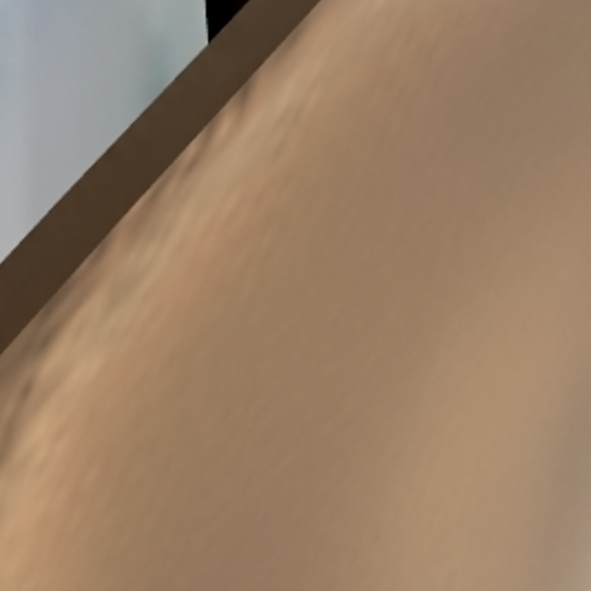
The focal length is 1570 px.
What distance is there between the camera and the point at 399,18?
0.697 ft

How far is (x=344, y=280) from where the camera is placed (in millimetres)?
221

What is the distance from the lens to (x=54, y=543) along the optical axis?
0.194 metres

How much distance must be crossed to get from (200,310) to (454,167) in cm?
5.2

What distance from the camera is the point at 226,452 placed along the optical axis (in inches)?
8.42

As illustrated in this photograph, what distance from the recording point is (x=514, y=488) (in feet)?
0.878

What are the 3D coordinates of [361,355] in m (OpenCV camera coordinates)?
(0.010, 0.009, 0.229)

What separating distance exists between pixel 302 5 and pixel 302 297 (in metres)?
0.040

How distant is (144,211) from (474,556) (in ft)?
0.349

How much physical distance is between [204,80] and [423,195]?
4.5cm

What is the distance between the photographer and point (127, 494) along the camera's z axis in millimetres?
202

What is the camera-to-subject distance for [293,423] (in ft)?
0.730

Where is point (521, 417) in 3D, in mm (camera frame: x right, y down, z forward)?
(38, 20, 263)

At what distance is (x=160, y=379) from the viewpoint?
0.199 metres

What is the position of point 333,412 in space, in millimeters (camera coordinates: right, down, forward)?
(5, 17, 228)

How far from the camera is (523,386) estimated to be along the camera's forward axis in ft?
0.856

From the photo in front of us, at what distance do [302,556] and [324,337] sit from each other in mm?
35

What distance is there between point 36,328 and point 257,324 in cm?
3.9
